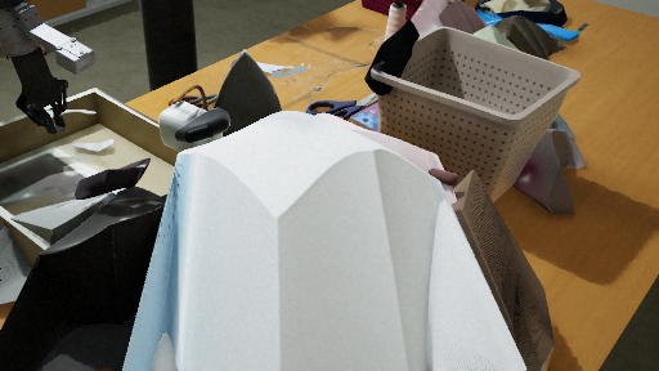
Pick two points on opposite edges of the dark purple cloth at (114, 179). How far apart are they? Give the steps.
Actual span: about 10.1 cm
Edges: (76, 190), (145, 171)
Span in pixels = sqrt((145 - 76)^2 + (190 - 171)^2) = 72 px
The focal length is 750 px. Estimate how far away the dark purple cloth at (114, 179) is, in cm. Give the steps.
Depth = focal length * actual span / span in pixels = 750 * 10.1 / 72 = 105.2 cm
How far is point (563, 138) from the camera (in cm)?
140.4
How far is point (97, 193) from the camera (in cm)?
107.1
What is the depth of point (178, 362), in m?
0.866
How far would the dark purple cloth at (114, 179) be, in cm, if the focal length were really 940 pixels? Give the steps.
Depth = focal length * actual span / span in pixels = 940 * 10.1 / 72 = 131.9 cm
